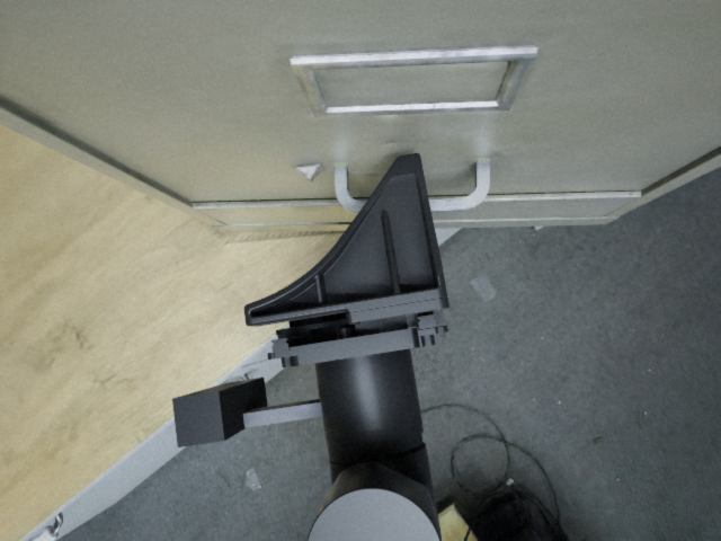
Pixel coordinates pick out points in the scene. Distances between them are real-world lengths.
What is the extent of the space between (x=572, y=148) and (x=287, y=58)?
0.184 metres

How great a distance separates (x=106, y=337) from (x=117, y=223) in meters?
0.119

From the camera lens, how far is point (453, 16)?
176 millimetres

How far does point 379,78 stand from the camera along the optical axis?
221 mm

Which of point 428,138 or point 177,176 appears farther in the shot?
point 177,176

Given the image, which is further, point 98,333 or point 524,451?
point 524,451

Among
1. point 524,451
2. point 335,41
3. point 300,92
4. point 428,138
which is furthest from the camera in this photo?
point 524,451

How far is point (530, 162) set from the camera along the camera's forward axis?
34.3 centimetres

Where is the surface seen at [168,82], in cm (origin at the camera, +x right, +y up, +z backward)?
(-7.7, 7.6, -22.4)

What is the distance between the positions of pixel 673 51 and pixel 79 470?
0.610m

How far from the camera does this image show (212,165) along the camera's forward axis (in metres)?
0.343

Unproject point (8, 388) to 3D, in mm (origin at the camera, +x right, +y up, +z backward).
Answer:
(-367, -123, -580)

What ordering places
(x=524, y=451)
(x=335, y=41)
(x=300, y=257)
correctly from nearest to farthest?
1. (x=335, y=41)
2. (x=300, y=257)
3. (x=524, y=451)

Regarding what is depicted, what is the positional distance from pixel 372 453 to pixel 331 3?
0.715 ft

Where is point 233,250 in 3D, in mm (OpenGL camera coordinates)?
(-130, 20, -573)

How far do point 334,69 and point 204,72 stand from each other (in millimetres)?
50

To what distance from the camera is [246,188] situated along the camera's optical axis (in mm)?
406

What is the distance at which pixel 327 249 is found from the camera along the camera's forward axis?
56.4cm

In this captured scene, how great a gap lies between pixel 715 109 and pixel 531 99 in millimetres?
91

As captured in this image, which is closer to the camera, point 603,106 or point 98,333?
point 603,106

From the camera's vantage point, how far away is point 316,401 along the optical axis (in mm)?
324

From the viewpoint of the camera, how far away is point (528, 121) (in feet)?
0.888

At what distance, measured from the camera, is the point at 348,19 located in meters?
0.177
